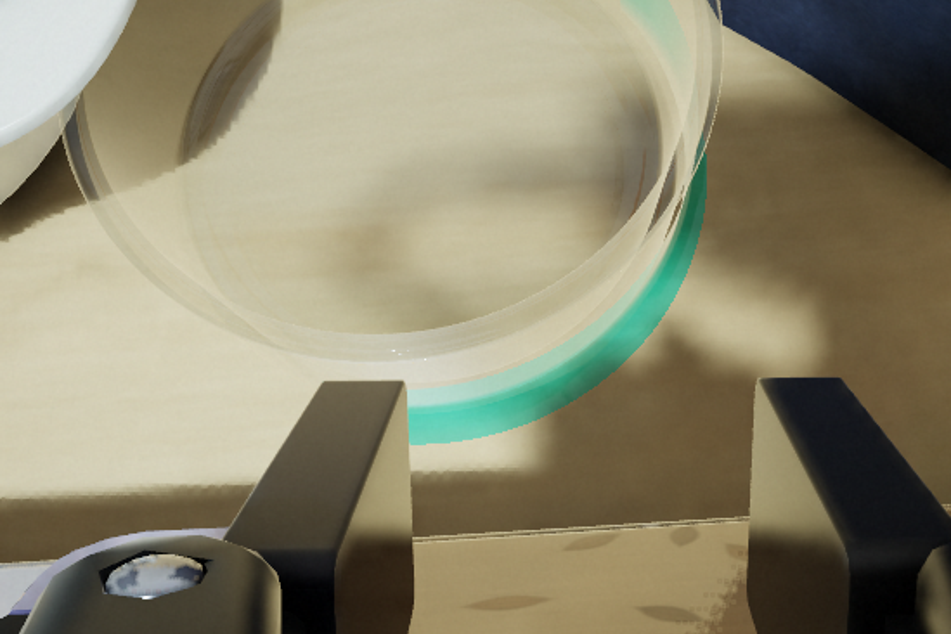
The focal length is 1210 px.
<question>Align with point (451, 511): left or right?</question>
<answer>To grasp point (451, 511), the jaws have to slide left.</answer>
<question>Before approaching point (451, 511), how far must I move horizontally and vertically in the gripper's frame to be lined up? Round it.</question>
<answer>The alignment correction needed for point (451, 511) in the end effector's frame is 3 centimeters to the left and 8 centimeters down.</answer>
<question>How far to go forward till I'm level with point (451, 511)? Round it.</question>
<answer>In the pointing direction, the distance still to close between the jaws and point (451, 511) is 19 centimeters.</answer>
